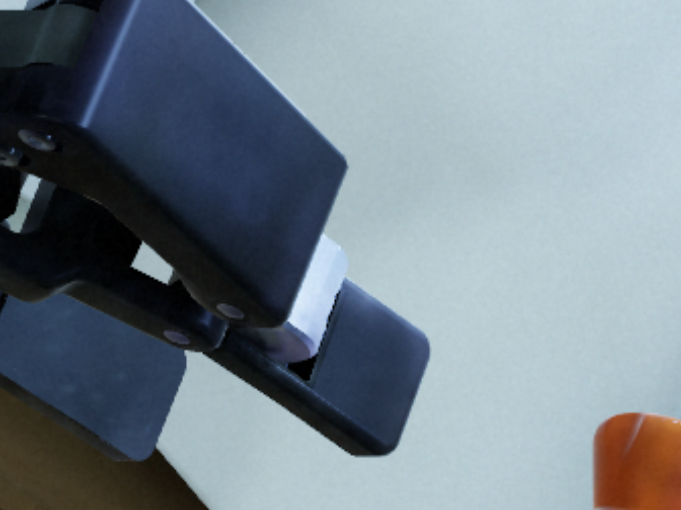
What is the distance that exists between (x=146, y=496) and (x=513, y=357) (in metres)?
0.625

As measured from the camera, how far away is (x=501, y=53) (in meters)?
0.758

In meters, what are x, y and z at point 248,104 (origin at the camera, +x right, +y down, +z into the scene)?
(-0.013, -0.021, 0.497)

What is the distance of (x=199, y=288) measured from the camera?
506mm

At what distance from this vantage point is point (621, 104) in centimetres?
72.2

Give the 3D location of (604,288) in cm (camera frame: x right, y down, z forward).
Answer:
(5.0, 0.6, 69.5)

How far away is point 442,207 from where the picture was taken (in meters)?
0.744

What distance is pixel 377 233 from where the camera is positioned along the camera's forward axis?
29.69 inches

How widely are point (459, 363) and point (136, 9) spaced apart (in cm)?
24.7

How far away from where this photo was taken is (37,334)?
58.4 cm

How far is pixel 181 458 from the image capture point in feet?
2.492

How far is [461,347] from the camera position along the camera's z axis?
716 millimetres

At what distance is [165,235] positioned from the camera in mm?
493

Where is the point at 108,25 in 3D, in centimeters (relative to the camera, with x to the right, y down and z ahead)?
(-3.0, -3.0, 47.5)
